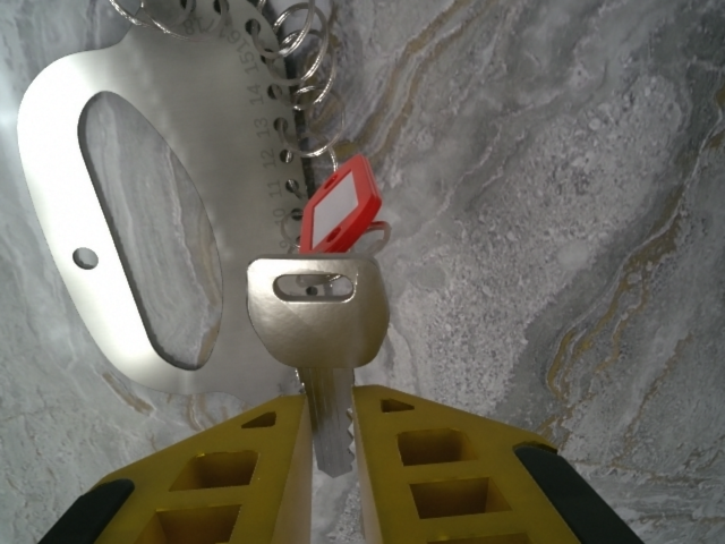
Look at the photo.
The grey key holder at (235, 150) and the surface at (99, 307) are 7.4 cm apart.
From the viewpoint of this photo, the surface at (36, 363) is 18.4 cm away.
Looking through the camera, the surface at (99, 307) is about 17.5 cm away.
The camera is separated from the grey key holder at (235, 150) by 15.6 cm.
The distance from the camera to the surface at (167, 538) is 6.3 cm.
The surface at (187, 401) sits 19.8 cm from the camera.
